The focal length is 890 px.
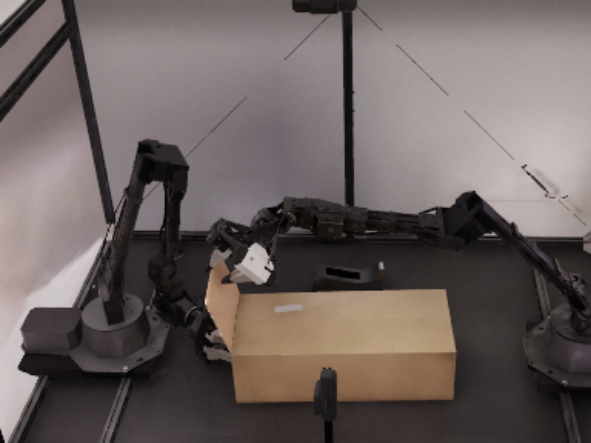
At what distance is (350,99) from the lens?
193.1 centimetres

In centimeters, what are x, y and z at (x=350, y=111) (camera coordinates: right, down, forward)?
(12.0, -24.1, 194.7)

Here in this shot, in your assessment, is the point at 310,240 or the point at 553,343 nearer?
the point at 553,343

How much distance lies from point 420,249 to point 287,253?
31.9 cm

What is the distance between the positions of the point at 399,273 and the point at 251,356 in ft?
1.719

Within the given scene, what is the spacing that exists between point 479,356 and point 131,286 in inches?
31.49

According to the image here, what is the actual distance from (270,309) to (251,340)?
3.76 inches

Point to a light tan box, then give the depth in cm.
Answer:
(414, 348), 163.9 cm

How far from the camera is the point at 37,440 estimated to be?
1.661 m

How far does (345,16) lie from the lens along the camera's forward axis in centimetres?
182.9

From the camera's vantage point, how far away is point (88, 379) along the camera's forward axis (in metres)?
1.795

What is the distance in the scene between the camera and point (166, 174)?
63.85 inches

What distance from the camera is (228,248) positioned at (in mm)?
1625

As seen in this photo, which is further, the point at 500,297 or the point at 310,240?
the point at 310,240

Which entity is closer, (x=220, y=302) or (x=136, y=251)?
(x=220, y=302)

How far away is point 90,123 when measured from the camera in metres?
2.037

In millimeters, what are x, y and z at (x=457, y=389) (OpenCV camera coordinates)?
(314, 326, 1719)

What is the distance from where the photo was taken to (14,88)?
161.5cm
